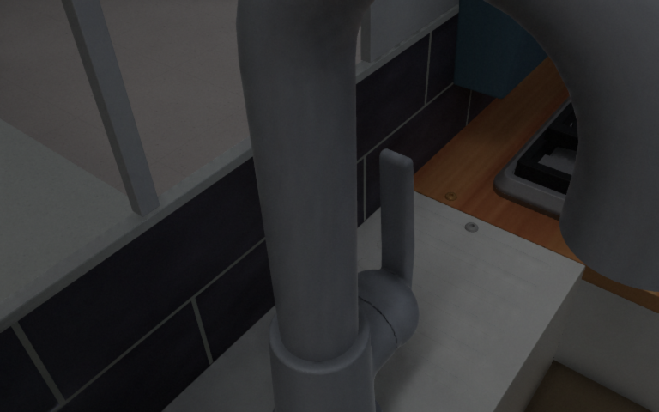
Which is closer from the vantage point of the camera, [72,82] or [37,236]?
[37,236]

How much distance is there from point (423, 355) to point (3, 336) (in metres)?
0.176

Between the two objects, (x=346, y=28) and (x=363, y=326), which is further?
(x=363, y=326)

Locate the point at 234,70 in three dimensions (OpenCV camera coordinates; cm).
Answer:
(-25.6, -36.5, 160.9)

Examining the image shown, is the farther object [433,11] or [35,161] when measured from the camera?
[35,161]

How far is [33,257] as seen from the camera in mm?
1094

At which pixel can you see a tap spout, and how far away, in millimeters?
[311,164], 141 millimeters

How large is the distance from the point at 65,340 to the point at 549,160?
0.290 m

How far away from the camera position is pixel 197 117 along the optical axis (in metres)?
1.438

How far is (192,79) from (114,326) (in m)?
1.442

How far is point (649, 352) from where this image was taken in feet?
1.066

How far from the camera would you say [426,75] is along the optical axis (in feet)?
1.124

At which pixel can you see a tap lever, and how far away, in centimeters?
(383, 293), 22.6 centimeters

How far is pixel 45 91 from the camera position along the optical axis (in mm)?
1563

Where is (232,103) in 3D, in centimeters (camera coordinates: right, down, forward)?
(-24.0, -25.5, 148.1)

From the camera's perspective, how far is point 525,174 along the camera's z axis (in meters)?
0.354

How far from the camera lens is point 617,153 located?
0.086 metres

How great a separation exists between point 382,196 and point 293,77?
3.68 inches

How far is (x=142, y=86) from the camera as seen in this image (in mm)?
1564
